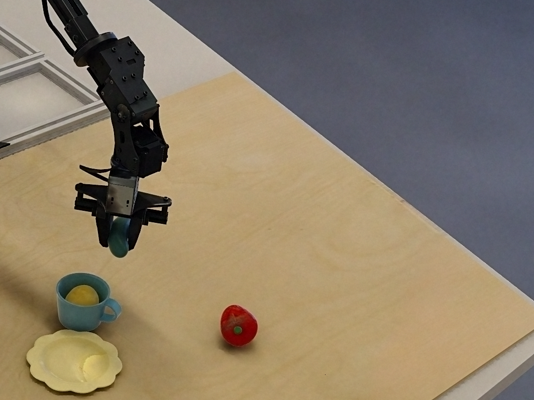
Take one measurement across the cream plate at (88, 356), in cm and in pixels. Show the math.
Actual size ~ 9.9 cm
Edges: (26, 356), (121, 366)
Size in pixels = sqrt((121 - 26)**2 + (366 - 356)**2) = 96 px
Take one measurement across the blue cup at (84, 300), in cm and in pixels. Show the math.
Actual size ~ 6.4 cm
Edges: (73, 273), (96, 327)
Size in pixels = sqrt((96 - 73)**2 + (327 - 273)**2) = 59 px
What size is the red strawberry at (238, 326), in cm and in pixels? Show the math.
Actual size ~ 4.4 cm
Edges: (223, 311), (251, 340)
Size in pixels = sqrt((251 - 223)**2 + (340 - 311)**2) = 40 px
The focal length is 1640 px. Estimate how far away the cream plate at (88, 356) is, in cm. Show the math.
Distance = focal length * actual size / size in pixels = 1640 * 9.9 / 96 = 169.1 cm
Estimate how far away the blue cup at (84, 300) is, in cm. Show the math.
Distance = focal length * actual size / size in pixels = 1640 * 6.4 / 59 = 177.9 cm
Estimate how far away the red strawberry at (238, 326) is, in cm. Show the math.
Distance = focal length * actual size / size in pixels = 1640 * 4.4 / 40 = 180.4 cm
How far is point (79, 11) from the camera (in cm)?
167.6
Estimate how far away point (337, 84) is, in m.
3.707
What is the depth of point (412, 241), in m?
1.995
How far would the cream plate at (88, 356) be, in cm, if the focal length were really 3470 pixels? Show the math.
Distance = focal length * actual size / size in pixels = 3470 * 9.9 / 96 = 357.8 cm
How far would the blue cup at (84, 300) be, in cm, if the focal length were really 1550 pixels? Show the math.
Distance = focal length * actual size / size in pixels = 1550 * 6.4 / 59 = 168.1 cm
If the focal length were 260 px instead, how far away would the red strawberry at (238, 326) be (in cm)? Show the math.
Distance = focal length * actual size / size in pixels = 260 * 4.4 / 40 = 28.6 cm
